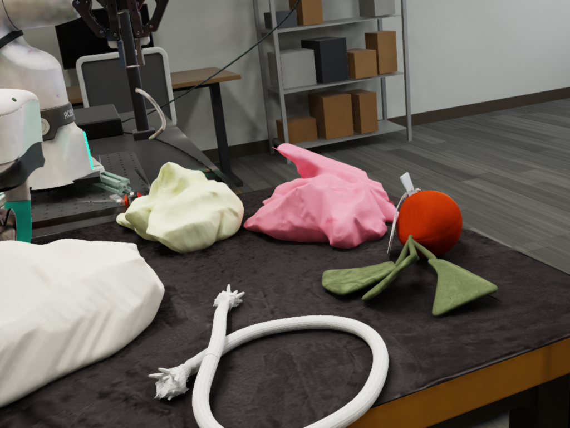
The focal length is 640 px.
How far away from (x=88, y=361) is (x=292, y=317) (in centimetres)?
19.2

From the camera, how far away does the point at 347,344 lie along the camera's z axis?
561mm

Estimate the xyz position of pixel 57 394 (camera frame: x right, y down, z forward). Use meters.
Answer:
(-0.190, 0.151, 0.532)

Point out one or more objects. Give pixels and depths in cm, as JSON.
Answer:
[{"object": "ball", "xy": [439, 215], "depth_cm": 67.4}, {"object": "white rope", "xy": [205, 369], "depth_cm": 50.4}]

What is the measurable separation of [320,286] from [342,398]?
198 millimetres

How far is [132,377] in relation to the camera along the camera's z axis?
542 millimetres

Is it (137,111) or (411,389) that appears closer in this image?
(411,389)

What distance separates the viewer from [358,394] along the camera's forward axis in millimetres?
470

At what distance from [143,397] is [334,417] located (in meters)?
0.16

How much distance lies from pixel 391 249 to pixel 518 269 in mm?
147

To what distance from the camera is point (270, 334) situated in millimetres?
591

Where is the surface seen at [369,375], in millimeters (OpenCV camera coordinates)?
(66, 126, 497)

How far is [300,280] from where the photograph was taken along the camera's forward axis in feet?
2.28

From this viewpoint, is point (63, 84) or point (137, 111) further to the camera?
point (137, 111)

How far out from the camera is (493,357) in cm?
51.8

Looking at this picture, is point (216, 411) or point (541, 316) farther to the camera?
point (541, 316)

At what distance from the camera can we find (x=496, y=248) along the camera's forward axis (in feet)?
2.38

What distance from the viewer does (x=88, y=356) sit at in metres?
0.57
